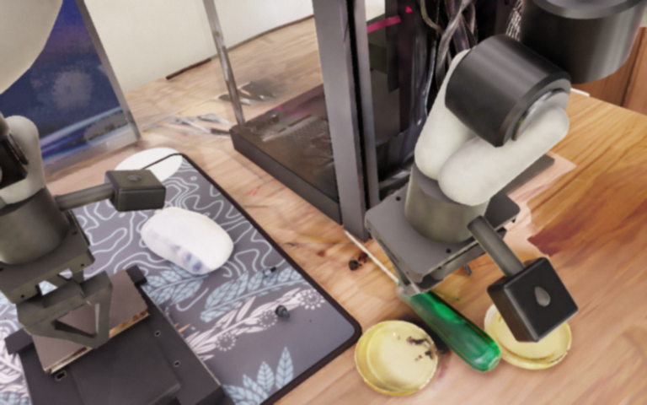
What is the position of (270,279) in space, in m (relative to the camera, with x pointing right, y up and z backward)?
(-0.054, -0.079, -0.508)

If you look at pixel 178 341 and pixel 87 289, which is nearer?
pixel 87 289

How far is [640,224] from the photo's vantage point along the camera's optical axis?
508mm

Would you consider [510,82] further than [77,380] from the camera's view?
No

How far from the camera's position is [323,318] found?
46.4 centimetres

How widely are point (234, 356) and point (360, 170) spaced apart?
208 millimetres

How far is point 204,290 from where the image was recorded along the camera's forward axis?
0.508 m

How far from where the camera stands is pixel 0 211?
1.179ft

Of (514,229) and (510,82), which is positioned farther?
(514,229)

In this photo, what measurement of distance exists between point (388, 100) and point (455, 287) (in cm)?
33.3

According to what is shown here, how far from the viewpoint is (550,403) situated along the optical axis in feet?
1.252

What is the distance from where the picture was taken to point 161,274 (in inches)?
20.98

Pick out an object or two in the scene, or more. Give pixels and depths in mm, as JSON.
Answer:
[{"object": "green screwdriver", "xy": [467, 344], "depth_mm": 403}, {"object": "white mouse", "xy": [169, 228], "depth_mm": 531}, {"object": "round gold dish", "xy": [393, 372], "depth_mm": 414}, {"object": "white round disc", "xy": [131, 161], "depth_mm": 712}]

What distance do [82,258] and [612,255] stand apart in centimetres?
48.0

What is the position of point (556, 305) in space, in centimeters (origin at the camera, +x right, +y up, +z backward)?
(14.8, -6.6, -31.4)

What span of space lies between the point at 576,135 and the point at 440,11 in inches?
9.67

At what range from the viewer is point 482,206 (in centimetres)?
32.8

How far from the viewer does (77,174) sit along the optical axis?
2.327ft
